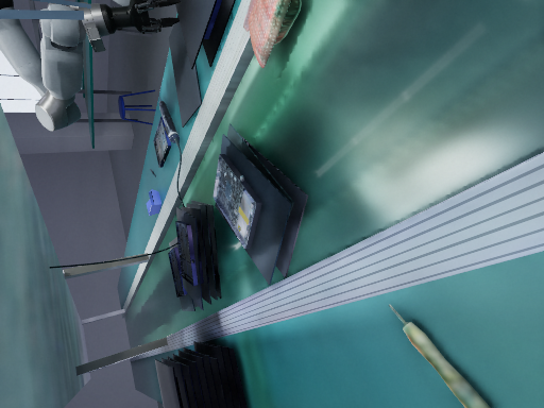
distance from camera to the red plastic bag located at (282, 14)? 578 mm
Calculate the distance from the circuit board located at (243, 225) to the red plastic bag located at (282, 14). 442 mm
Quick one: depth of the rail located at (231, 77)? 806 mm
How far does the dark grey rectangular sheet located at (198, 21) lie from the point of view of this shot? 823 mm
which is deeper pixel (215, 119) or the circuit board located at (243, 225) Pixel (215, 119)
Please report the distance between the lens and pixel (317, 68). 584 mm
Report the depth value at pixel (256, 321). 862 mm
